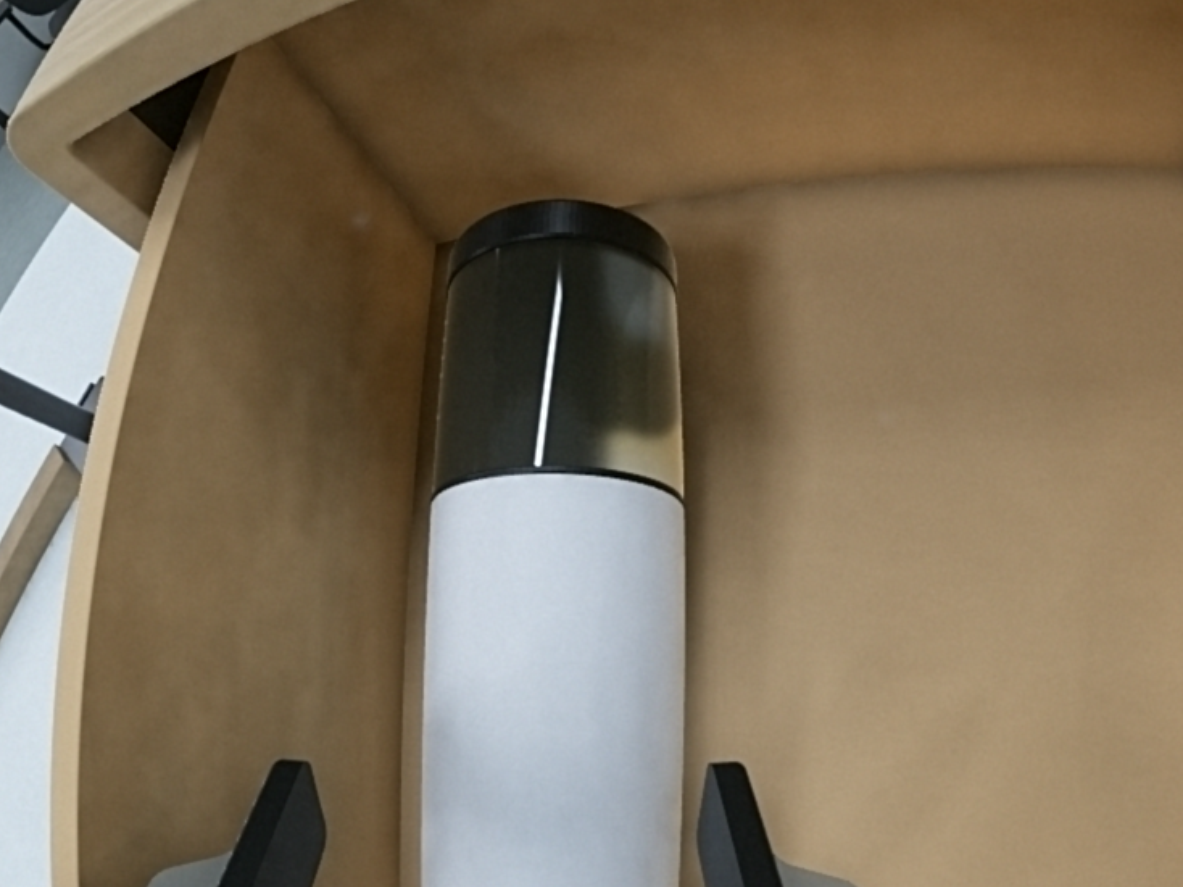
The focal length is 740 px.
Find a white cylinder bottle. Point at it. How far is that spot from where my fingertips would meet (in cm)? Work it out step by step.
Where the fingertips would meet: at (508, 777), depth ≈ 13.2 cm
White cylinder bottle: at (595, 678), depth ≈ 13.6 cm
Forward = object depth - fingertip depth = 13.6 - 13.2 = 0.4 cm
Right of the fingertips ≈ 1.6 cm
Down from the fingertips ≈ -1.9 cm
Straight-line distance = sqrt(forward^2 + right^2 + down^2) = sqrt(0.4^2 + 1.6^2 + (-1.9)^2) = 2.5 cm
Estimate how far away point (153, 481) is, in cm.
12.4
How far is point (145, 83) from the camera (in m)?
0.10
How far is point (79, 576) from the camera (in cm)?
10.9
